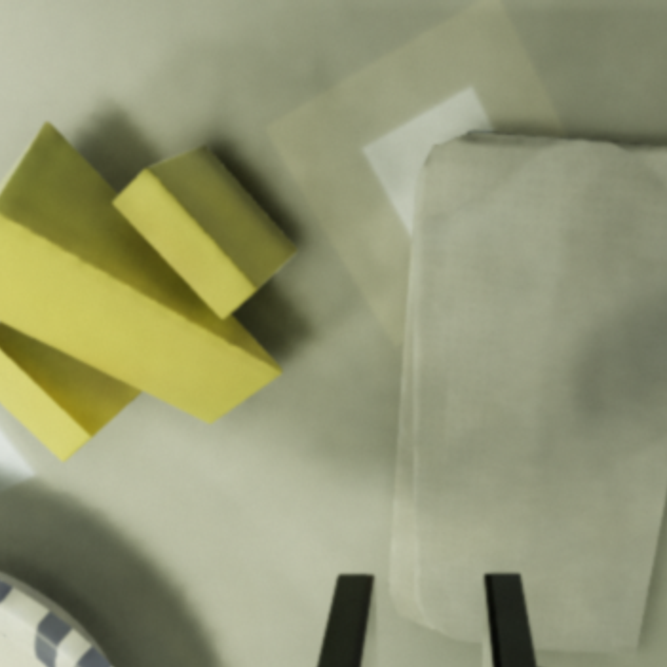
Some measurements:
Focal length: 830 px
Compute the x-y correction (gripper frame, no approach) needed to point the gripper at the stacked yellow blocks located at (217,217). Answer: 4.2 centimeters to the left; 7.1 centimeters up
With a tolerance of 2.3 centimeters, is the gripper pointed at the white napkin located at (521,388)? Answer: no
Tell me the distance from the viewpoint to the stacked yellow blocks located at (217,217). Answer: around 16.3 centimeters
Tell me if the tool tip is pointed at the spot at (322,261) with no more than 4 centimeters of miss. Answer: no
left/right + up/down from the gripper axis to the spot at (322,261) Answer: 2.5 centimeters to the left; 5.8 centimeters up
